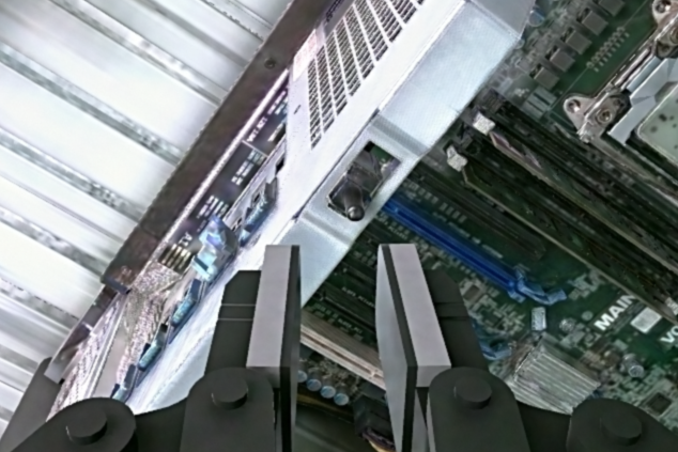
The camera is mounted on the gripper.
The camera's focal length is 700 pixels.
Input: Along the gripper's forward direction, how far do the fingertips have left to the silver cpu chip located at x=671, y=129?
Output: 182 mm
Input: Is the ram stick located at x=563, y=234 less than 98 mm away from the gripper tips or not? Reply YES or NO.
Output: NO
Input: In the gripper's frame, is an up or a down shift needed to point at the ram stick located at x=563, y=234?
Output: down
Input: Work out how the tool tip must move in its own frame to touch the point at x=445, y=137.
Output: 57 mm right / 46 mm down / 189 mm forward
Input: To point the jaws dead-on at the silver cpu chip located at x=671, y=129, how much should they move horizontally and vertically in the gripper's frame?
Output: 159 mm right / 39 mm down
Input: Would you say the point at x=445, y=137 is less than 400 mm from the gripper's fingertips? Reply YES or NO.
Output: YES
